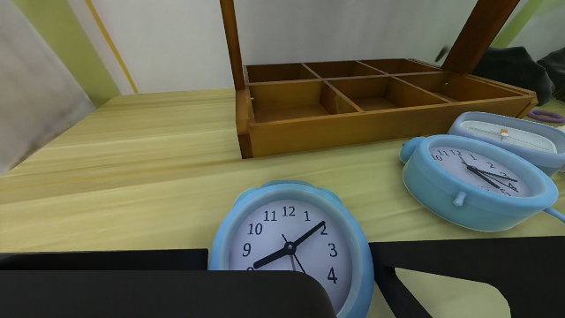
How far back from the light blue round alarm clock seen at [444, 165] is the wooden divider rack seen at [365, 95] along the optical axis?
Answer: approx. 18.3 cm
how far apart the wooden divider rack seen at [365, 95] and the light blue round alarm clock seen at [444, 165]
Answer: approx. 22.3 cm
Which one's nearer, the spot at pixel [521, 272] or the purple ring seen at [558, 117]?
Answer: the spot at pixel [521, 272]
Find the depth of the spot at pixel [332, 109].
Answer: approx. 26.9 cm
